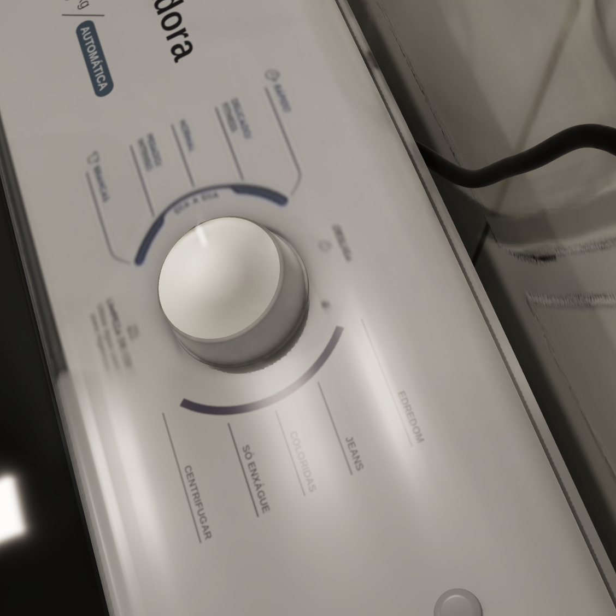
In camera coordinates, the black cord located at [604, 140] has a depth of 38.3 cm.
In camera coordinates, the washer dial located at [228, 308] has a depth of 43.3 cm.
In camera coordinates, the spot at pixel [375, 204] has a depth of 45.7 cm.
